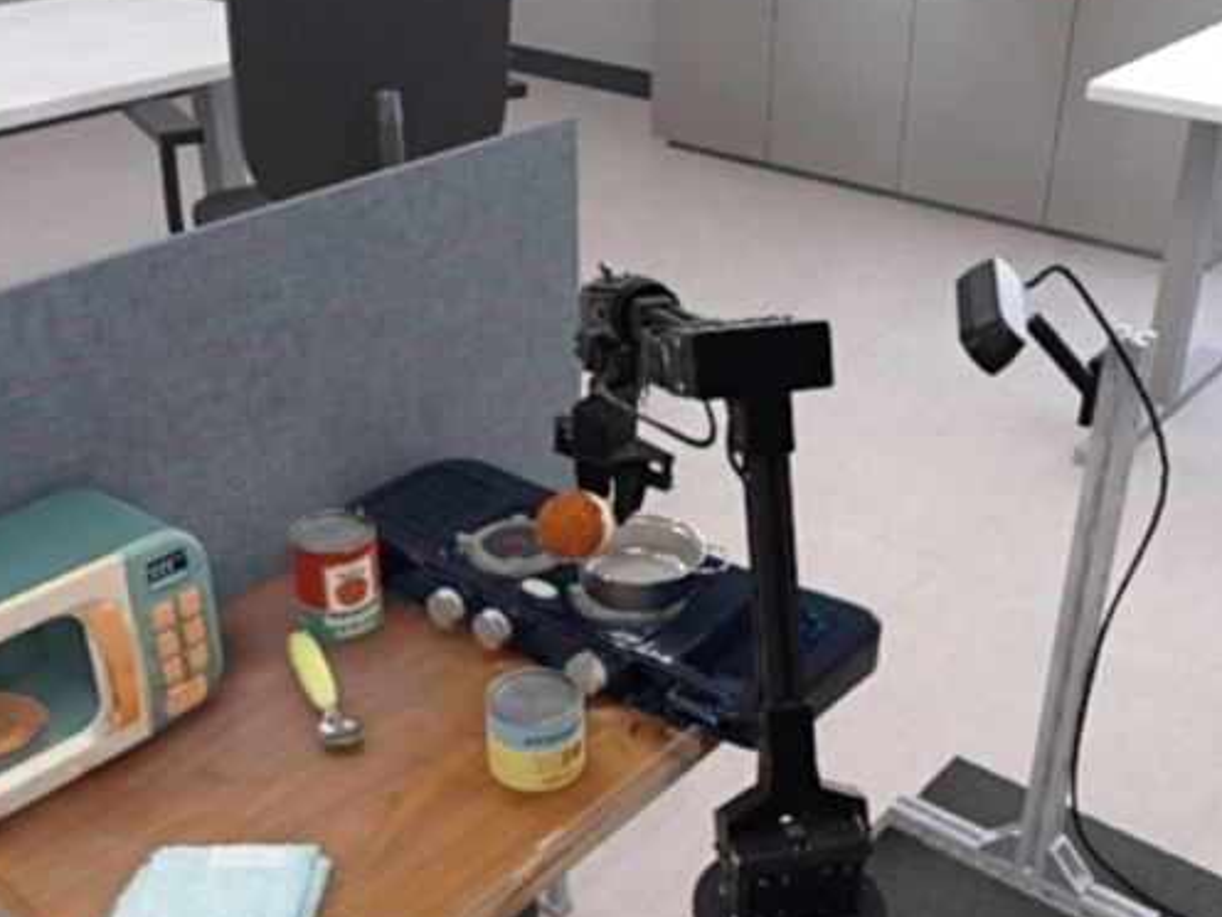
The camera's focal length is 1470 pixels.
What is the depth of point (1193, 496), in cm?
274.6
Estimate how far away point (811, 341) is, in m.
0.707
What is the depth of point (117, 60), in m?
2.592
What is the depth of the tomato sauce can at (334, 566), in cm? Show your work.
Real span: about 10.3 cm
Endpoints: (328, 513), (345, 643)
Span in pixels = sqrt((345 - 328)^2 + (643 - 513)^2) = 131 px
Distance = focal length * real span / span in pixels = 1470 * 10.3 / 131 = 115.6 cm
